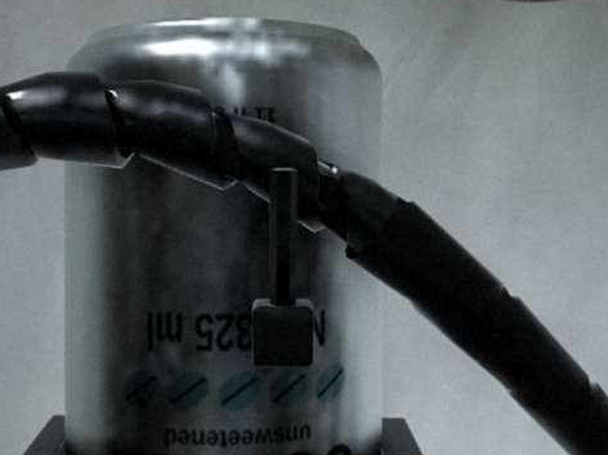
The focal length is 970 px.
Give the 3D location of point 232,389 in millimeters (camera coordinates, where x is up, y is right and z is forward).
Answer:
(-25, -11, 150)

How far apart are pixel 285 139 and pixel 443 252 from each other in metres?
0.028

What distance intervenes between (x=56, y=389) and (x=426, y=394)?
12.7 cm

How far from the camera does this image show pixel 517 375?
0.149 m

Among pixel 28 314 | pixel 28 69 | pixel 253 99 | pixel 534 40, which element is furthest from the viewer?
pixel 534 40

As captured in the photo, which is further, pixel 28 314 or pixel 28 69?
pixel 28 314

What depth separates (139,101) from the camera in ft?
0.429

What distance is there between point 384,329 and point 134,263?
0.204 meters

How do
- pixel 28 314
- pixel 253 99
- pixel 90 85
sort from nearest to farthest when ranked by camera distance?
pixel 90 85 < pixel 253 99 < pixel 28 314

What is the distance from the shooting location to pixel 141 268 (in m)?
0.152

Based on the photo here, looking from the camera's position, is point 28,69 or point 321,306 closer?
point 321,306

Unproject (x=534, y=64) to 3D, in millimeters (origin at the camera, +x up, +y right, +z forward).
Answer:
(57, 80, 339)

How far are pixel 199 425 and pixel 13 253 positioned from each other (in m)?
0.132

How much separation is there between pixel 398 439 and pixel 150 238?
0.200 feet

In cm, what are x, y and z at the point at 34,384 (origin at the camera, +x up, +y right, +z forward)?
(-4.8, -8.3, 29.7)

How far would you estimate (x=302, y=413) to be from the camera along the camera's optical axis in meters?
0.154

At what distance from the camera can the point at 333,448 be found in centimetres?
15.8

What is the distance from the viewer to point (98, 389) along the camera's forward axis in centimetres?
15.7

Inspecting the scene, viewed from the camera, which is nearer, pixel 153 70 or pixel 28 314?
pixel 153 70

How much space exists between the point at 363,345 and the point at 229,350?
0.083ft

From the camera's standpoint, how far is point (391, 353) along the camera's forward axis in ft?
1.133

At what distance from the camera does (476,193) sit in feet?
1.121

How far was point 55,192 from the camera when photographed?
281 millimetres
